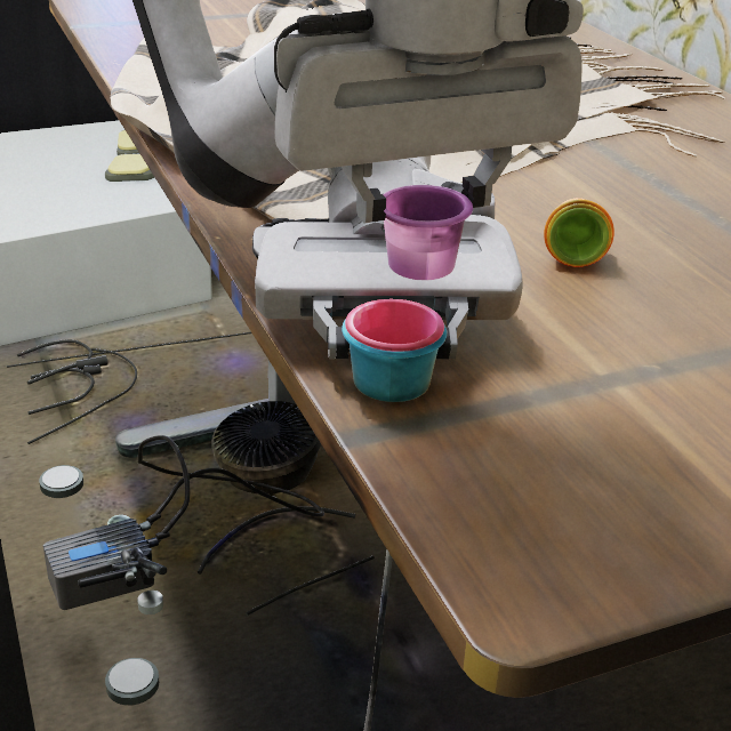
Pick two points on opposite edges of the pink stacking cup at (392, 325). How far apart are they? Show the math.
Actual span ~ 7.1 cm
Opposite edges: (344, 325), (444, 325)
Span in pixels = 444 - 344 = 100 px
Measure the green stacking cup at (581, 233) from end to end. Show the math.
Actual span ~ 5.0 cm
Opposite edges: (558, 257), (600, 215)
Span in pixels = sqrt((600 - 558)**2 + (257 - 215)**2) = 59 px
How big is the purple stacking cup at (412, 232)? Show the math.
Actual span ~ 5.2 cm
Opposite edges: (385, 232), (462, 232)
Span in pixels = 462 - 385 = 77 px
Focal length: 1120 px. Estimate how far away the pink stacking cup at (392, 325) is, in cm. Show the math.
Depth = focal length * actual span / span in pixels = 1120 * 7.1 / 100 = 79.5 cm
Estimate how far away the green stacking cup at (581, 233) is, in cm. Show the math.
Depth = focal length * actual span / span in pixels = 1120 * 5.0 / 59 = 94.9 cm
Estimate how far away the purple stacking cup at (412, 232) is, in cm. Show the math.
Depth = focal length * actual span / span in pixels = 1120 * 5.2 / 77 = 75.6 cm
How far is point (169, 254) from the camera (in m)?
2.586
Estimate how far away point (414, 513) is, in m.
0.698
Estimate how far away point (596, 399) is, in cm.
81.4
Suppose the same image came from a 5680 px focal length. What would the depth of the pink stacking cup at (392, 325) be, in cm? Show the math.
Depth = focal length * actual span / span in pixels = 5680 * 7.1 / 100 = 403.3 cm
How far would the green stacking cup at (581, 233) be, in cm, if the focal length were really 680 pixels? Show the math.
Depth = focal length * actual span / span in pixels = 680 * 5.0 / 59 = 57.6 cm
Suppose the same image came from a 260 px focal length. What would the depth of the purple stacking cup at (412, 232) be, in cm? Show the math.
Depth = focal length * actual span / span in pixels = 260 * 5.2 / 77 = 17.6 cm
